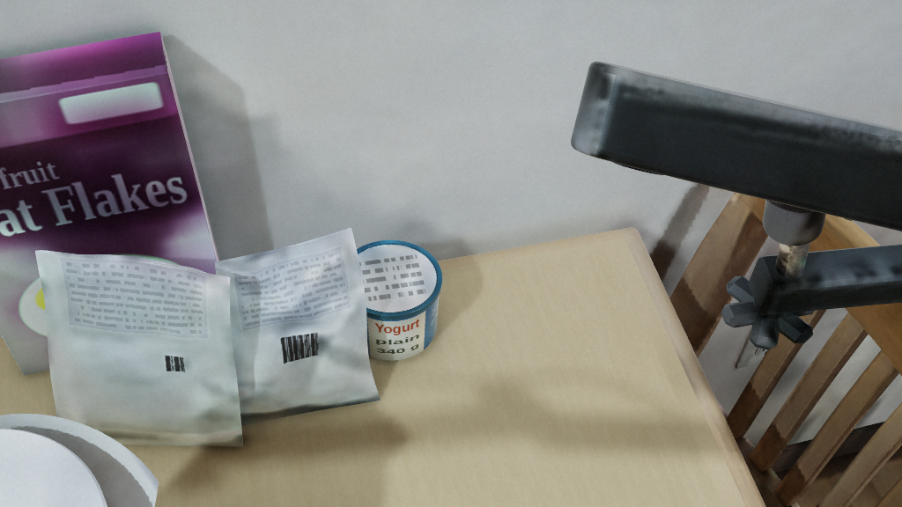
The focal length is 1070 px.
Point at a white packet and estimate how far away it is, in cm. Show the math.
Pixel: (281, 347)
Endpoints: (48, 355), (367, 331)
Size in pixels = sqrt((367 - 48)^2 + (355 - 331)^2) = 320 px
Actual size: about 25.5 cm
Distance from the camera = focal length * actual size / size in pixels = 1070 * 25.5 / 320 = 85.3 cm
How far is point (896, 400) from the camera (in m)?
1.698
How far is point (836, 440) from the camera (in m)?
1.037
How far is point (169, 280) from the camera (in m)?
0.802
